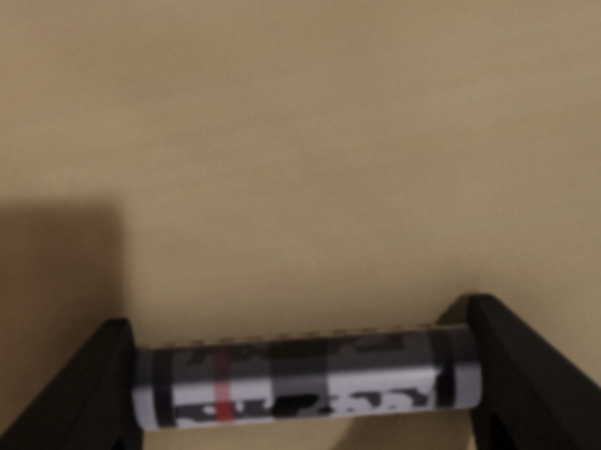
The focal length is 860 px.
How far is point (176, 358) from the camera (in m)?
0.107
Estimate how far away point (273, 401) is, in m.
0.105
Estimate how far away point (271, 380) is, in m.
0.105
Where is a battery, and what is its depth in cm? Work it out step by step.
Position in the image: (376, 384)
Edges: (132, 390), (479, 365)
Apparent span = √((479 − 132)² + (390 − 365)²) = 348 px
True span ≈ 4.2 cm
Depth = focal length × true span ÷ apparent span = 860 × 4.2 ÷ 348 = 10.4 cm
